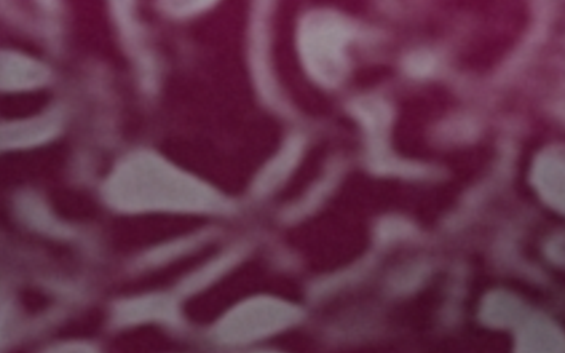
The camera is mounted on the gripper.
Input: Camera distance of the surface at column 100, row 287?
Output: ~4.2 in
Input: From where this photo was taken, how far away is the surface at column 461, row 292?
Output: ~4.1 in
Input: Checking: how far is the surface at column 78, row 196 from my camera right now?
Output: ~4.1 in
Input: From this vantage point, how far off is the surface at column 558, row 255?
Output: ~4.1 in
